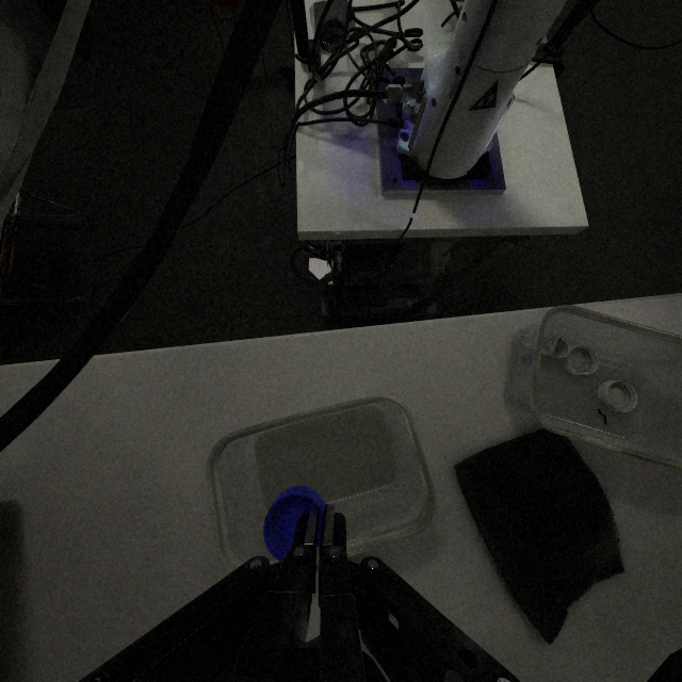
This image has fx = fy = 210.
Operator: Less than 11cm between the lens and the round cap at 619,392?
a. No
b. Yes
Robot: a. No
